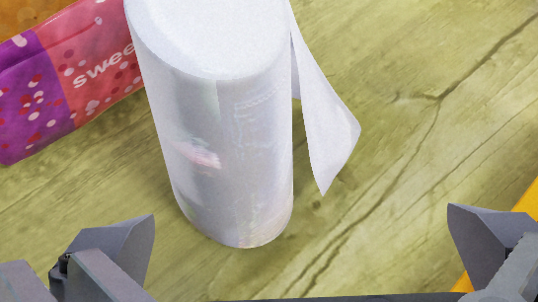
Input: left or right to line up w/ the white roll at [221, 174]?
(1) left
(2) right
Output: (1)
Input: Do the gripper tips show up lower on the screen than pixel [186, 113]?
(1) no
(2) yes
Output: (2)
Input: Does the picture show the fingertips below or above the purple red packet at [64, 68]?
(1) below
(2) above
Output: (1)
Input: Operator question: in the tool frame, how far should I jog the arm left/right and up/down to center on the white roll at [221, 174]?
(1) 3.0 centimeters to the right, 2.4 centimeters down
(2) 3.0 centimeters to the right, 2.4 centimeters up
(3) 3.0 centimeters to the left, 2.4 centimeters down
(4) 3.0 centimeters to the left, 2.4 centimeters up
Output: (3)
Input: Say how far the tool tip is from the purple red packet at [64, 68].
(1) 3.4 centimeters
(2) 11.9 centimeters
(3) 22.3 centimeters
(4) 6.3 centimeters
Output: (3)
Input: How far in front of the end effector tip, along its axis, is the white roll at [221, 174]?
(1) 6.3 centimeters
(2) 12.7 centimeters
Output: (2)
